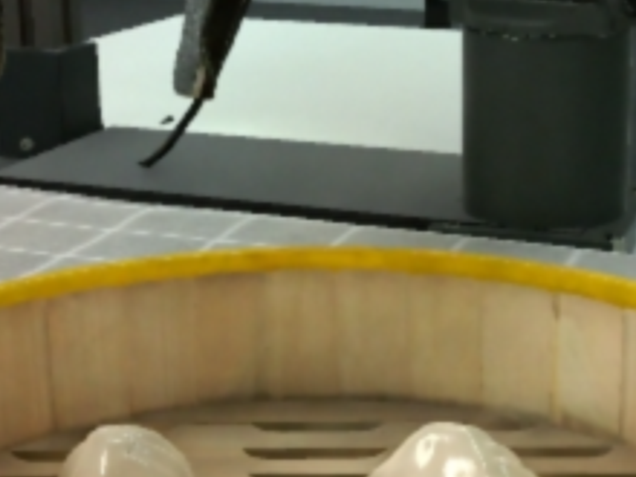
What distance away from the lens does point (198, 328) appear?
346 millimetres

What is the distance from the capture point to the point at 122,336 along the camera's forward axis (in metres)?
0.340

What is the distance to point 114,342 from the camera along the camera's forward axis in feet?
1.115

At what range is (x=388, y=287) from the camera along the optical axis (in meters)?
0.344

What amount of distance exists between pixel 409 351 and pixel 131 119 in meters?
0.600

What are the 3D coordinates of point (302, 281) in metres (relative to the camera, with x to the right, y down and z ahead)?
(-0.004, 0.010, 0.346)

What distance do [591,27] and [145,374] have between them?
289mm

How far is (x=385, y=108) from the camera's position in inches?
37.66

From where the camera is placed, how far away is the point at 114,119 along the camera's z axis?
0.922 m

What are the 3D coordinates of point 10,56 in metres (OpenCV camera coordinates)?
(-0.163, -0.097, 0.761)

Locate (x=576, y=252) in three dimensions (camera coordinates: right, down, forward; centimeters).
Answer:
(10.3, 0.6, 56.2)

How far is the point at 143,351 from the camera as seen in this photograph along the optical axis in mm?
343

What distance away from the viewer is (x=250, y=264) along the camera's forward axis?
1.120 feet

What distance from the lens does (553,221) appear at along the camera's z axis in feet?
1.931
